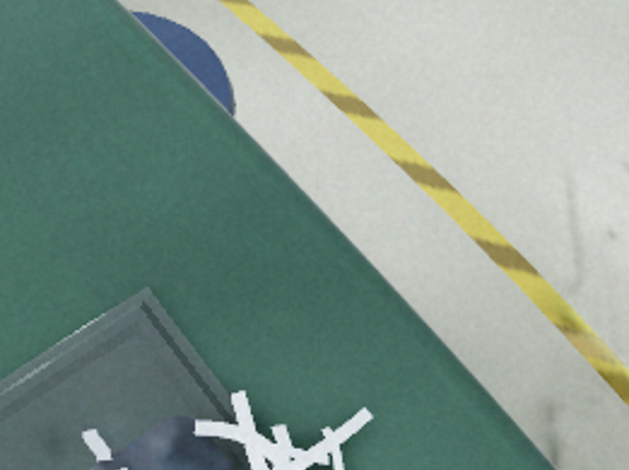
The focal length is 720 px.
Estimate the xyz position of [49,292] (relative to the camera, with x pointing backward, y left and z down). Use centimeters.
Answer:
(-25.4, 9.9, 2.0)

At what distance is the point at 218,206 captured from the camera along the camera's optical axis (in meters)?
0.281

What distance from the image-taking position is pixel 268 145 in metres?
1.235

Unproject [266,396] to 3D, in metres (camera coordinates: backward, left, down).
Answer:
(-0.238, 0.016, 0.055)

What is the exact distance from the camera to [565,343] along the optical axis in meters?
1.066

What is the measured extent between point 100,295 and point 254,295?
5.7 cm

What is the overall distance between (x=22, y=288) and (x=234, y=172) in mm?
96

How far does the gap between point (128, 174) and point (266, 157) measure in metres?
0.057

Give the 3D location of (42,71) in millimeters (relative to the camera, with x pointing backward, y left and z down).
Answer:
(-318, 128, -80)

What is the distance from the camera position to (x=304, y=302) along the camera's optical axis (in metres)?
0.260

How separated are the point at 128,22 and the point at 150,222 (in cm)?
12.5

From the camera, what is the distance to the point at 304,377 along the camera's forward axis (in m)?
0.243

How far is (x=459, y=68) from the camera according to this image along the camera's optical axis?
4.561ft

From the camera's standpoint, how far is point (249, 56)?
135.9 cm

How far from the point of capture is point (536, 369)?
3.401 feet

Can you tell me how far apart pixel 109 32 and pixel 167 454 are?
0.212 meters

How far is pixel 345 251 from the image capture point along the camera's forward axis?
274mm
